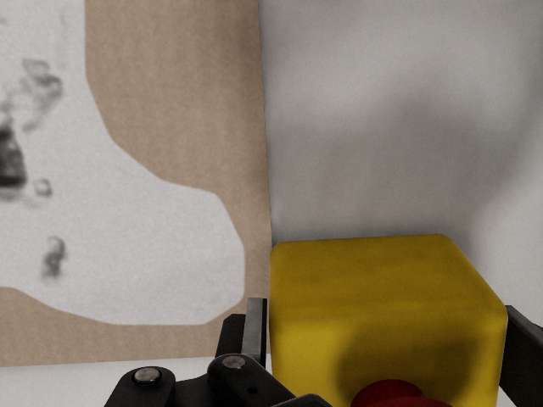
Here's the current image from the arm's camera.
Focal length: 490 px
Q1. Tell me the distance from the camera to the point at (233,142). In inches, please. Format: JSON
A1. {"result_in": 6.9}

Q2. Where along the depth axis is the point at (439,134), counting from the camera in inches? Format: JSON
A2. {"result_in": 7.0}

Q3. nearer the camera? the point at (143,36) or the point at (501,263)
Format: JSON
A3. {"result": "point at (143,36)"}

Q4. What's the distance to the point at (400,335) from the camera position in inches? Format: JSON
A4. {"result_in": 5.5}

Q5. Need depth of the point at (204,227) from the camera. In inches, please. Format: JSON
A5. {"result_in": 7.3}

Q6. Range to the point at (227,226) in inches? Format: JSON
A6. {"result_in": 7.3}

